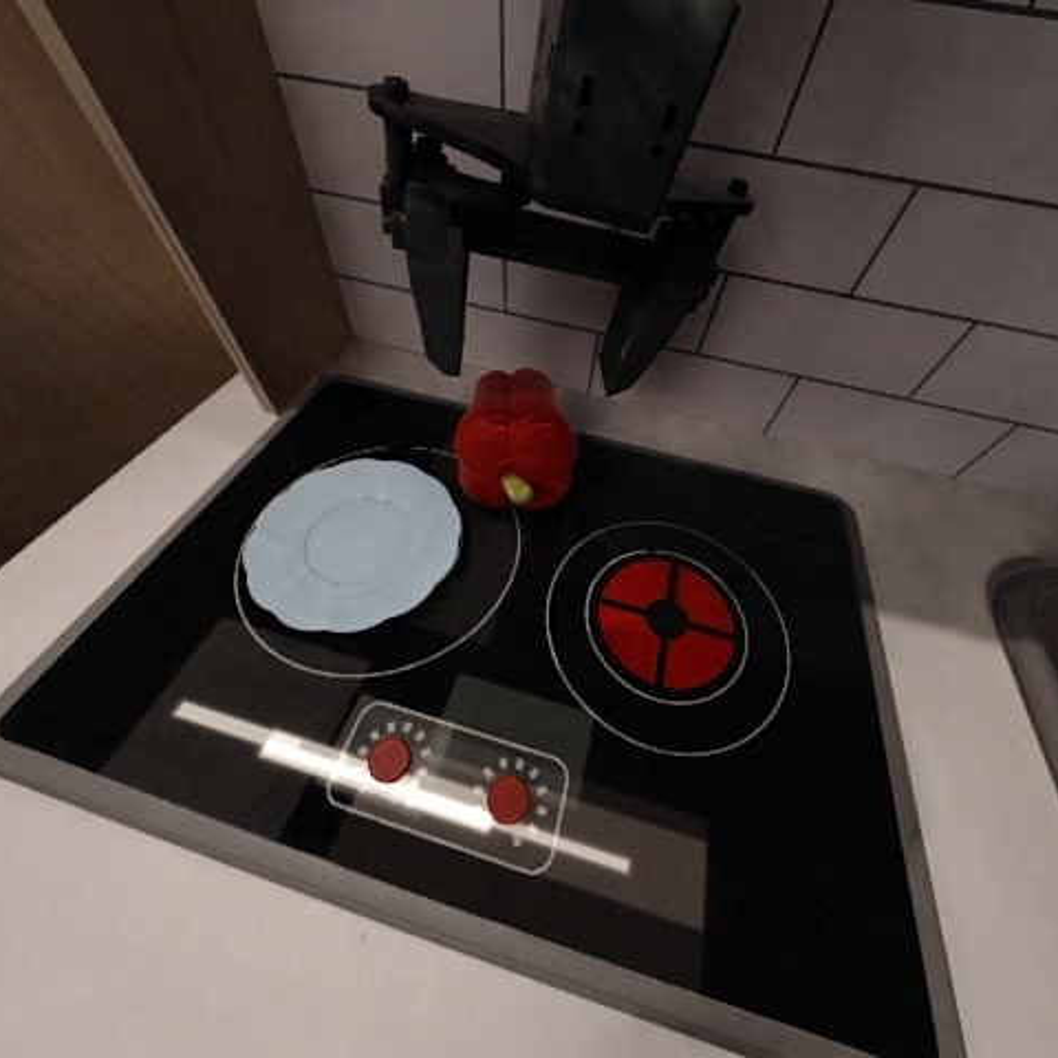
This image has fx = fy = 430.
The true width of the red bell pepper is 44 mm.
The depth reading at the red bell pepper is 151 mm.
